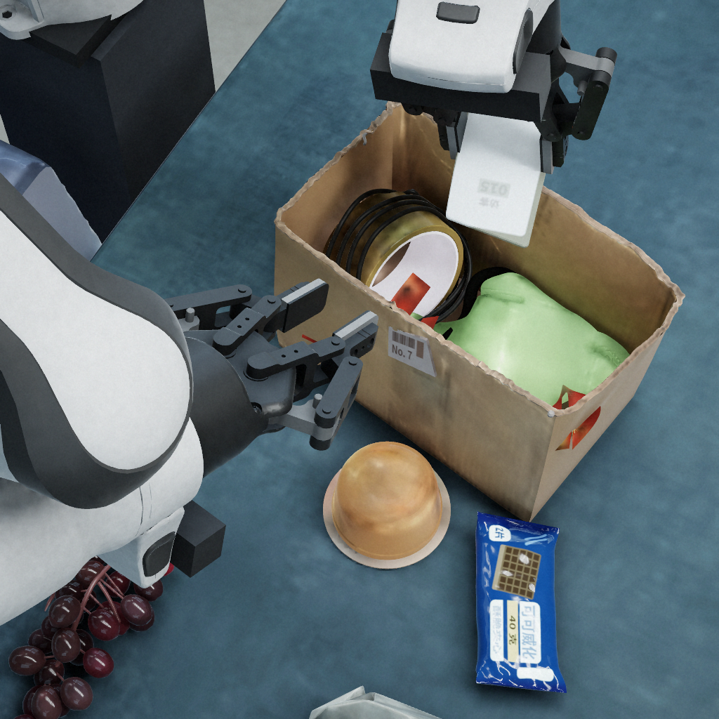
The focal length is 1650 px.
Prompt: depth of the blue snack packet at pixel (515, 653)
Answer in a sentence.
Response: The distance from the camera to the blue snack packet at pixel (515, 653) is 1051 millimeters.

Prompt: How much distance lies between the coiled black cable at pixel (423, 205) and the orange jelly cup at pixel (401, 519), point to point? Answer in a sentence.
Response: The vector from the coiled black cable at pixel (423, 205) to the orange jelly cup at pixel (401, 519) has a length of 218 millimeters.

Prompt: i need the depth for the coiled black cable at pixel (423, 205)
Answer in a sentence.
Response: Measured from the camera, the coiled black cable at pixel (423, 205) is 1133 millimeters away.

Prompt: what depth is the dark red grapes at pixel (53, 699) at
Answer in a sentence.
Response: From the viewpoint of this photo, the dark red grapes at pixel (53, 699) is 1044 millimeters away.

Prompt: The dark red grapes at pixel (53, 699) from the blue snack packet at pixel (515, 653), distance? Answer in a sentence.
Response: The actual distance between the dark red grapes at pixel (53, 699) and the blue snack packet at pixel (515, 653) is close to 294 millimeters.

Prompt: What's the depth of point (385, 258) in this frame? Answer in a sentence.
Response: The distance from the camera to point (385, 258) is 1105 millimeters.

